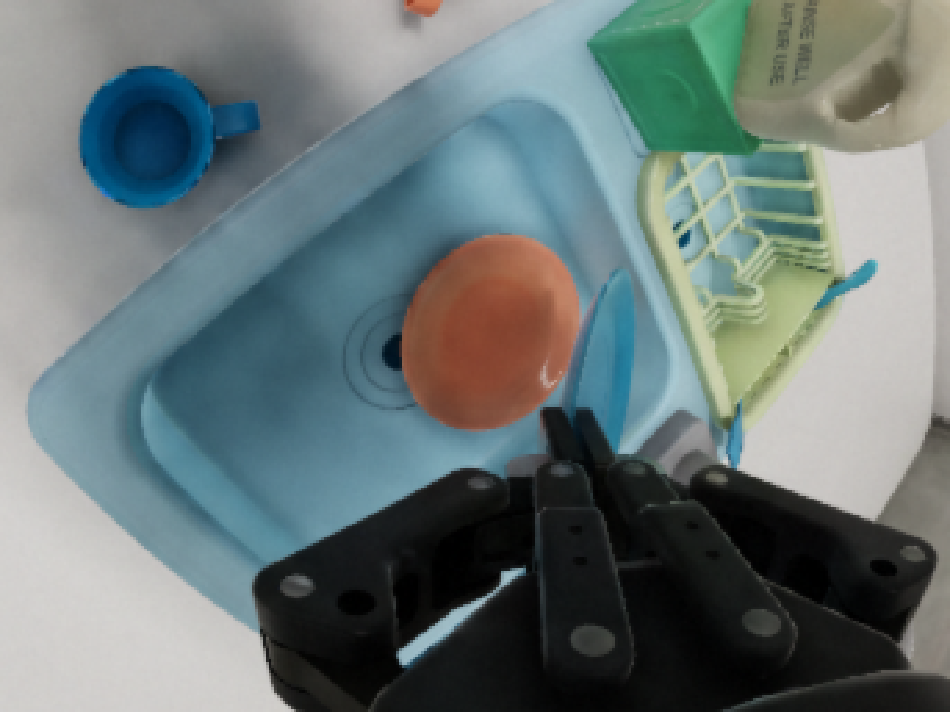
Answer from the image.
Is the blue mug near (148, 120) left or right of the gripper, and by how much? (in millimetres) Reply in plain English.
170 mm to the left.

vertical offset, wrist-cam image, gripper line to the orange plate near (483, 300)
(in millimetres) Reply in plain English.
Looks like 16 mm up.

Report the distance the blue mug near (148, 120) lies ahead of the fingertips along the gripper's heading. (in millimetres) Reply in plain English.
Approximately 79 mm.

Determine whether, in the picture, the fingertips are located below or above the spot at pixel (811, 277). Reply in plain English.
In the picture, the fingertips are below the spot at pixel (811, 277).

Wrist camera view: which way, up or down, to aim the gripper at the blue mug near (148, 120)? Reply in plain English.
Shift up, then it points at the blue mug near (148, 120).

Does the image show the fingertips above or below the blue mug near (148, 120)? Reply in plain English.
In the image, the fingertips are below the blue mug near (148, 120).

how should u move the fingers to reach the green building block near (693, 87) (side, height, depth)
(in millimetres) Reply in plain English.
Should be 49 mm to the right, 108 mm up and 35 mm forward.

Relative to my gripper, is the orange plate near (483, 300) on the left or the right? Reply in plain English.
Going by the photo, left.

